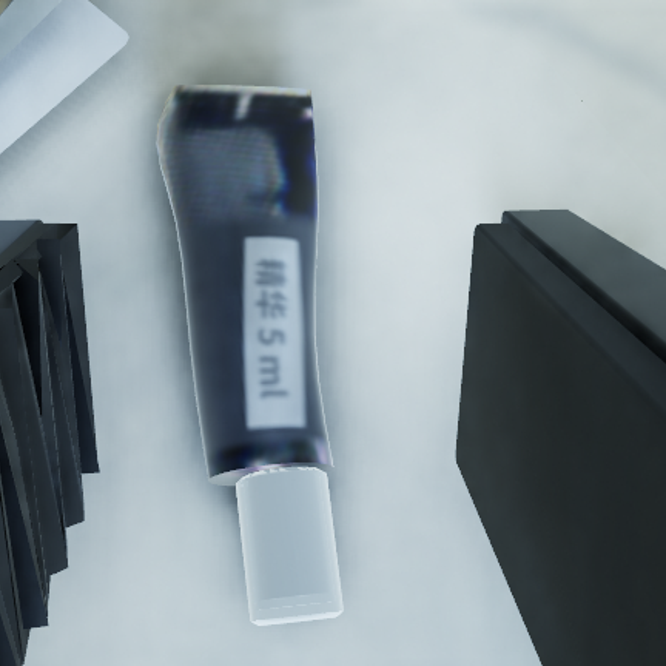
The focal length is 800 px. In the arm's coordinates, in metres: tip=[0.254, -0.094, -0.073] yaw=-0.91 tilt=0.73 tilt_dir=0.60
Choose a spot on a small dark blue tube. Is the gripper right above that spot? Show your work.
Small dark blue tube: pixel (248, 224)
Going straight down, the gripper lands at: (262, 409)
Gap right in the image ≈ -0.001 m
Gap up in the image ≈ 0.030 m
Image right, in the arm's axes = (cos(yaw), sin(yaw)) = (cos(-0.91), sin(-0.91)) = (0.614, -0.790)
Image up, in the arm's axes = (-sin(yaw), cos(yaw)) = (0.790, 0.614)
Move = gap right × image right + gap up × image up = -0.001 × (0.614, -0.790) + 0.030 × (0.790, 0.614) = (0.023, 0.019) m
Goal = tip + move = (0.254, -0.094) + (0.023, 0.019) = (0.277, -0.075) m
Length of the move = √(0.023² + 0.019²) = 0.030 m
Lined up (within 0.02 m)? 0.030 ≥ 0.02, so no
